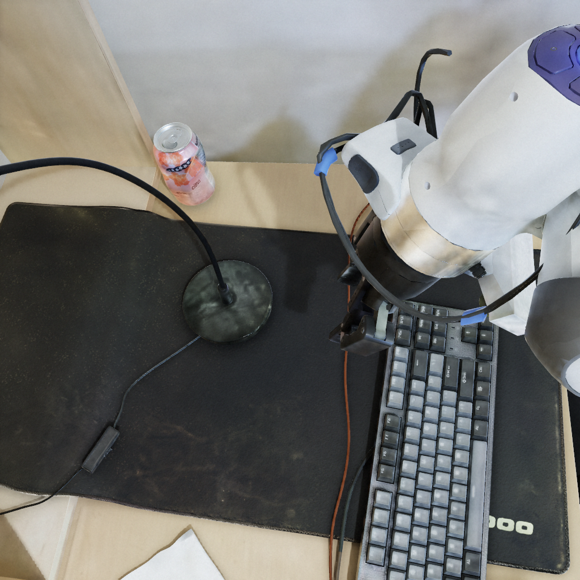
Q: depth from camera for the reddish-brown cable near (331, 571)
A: 0.653 m
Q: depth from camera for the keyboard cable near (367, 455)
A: 0.703 m
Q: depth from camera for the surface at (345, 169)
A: 0.907 m
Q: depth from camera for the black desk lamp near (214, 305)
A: 0.794 m
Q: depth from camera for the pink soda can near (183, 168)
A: 0.814 m
